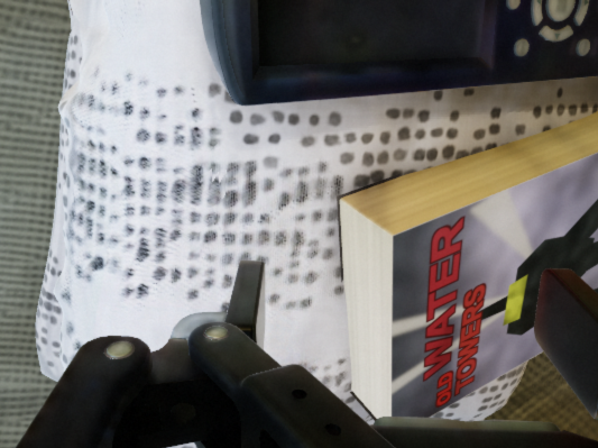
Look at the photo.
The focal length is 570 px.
### Please find the distance between the surface at (x=572, y=6) and the gripper's fingertips. In cm, please. Round it. Say it as you would aloud.
thirteen centimetres

### what in-plane offset gets the end effector aligned with the surface at (x=536, y=87) in the wrist cam view
In cm, please. Round it. Say it as you would aloud.
right: seven centimetres and up: four centimetres

### How far must the end effector move forward until its tips are level with the surface at (x=536, y=87)? In cm, please. Round it. Say it as you would aloud.
ten centimetres

